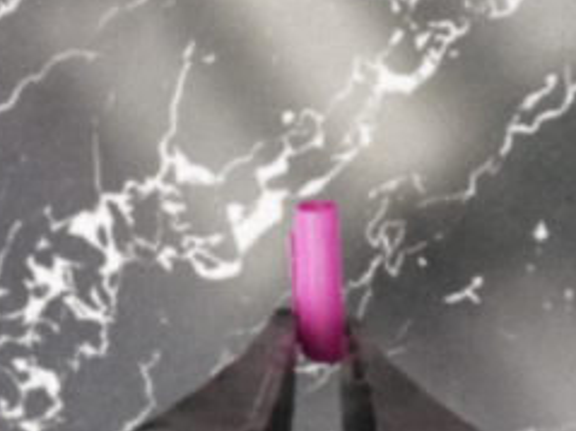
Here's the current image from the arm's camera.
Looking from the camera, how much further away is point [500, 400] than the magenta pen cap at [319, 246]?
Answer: 70 millimetres more distance.
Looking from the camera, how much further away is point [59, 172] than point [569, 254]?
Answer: 52 millimetres more distance.
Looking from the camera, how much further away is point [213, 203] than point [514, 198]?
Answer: 35 millimetres more distance.
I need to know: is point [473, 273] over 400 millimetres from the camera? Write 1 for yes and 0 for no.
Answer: 0
